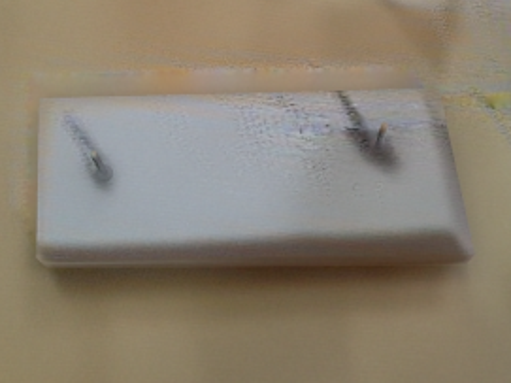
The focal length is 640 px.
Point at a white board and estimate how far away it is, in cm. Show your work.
Position in the image: (332, 170)
Edges: (38, 180), (458, 177)
Size in the image = √((458 − 38)² + (180 − 177)²) = 420 px
Real size ≈ 21.7 cm
Distance from the camera = focal length × real size / size in the image = 640 × 21.7 / 420 = 33.1 cm
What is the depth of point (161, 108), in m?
0.353
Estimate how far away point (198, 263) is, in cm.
31.7
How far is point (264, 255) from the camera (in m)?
0.307
